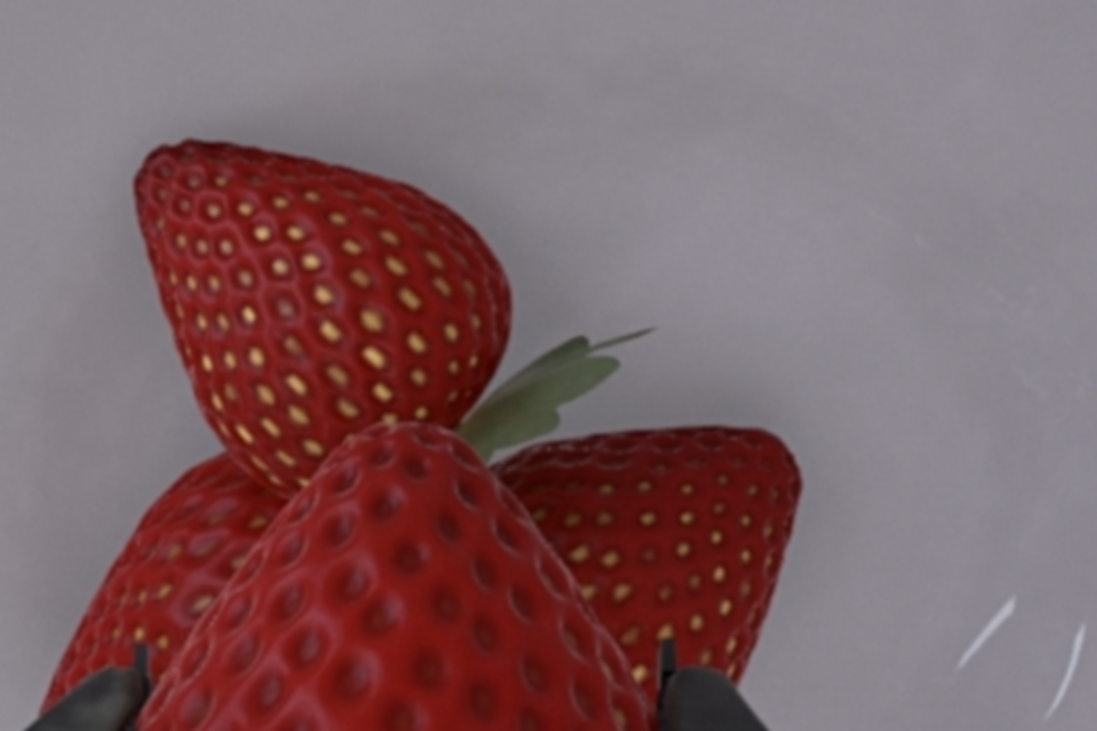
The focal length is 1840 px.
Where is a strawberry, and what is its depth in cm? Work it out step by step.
Pixel: (392, 292)
Endpoints: (137, 218), (522, 443)
Span in pixels = √((522 − 137)² + (443 − 218)²) = 446 px
Actual span ≈ 3.8 cm
Distance from the camera = focal length × actual span / span in pixels = 1840 × 3.8 / 446 = 15.7 cm
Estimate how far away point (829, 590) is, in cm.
19.1
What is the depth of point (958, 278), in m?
0.168
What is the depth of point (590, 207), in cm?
16.7
